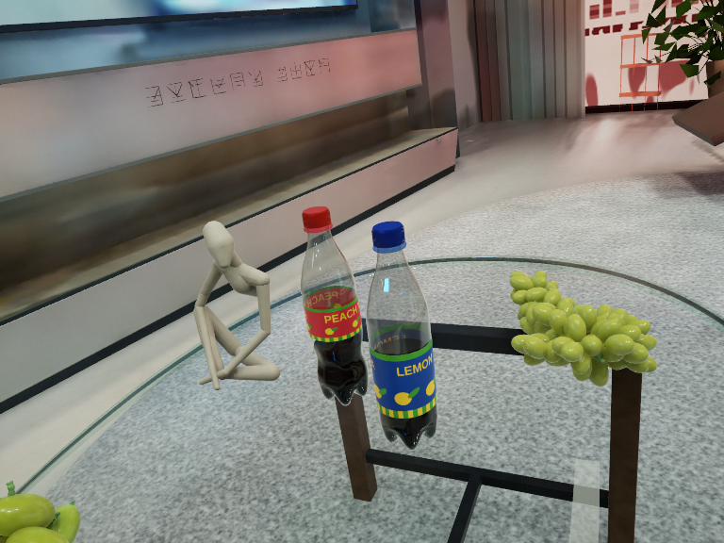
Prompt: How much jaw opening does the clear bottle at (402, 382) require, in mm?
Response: 60 millimetres

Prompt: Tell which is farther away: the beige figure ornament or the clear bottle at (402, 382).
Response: the beige figure ornament

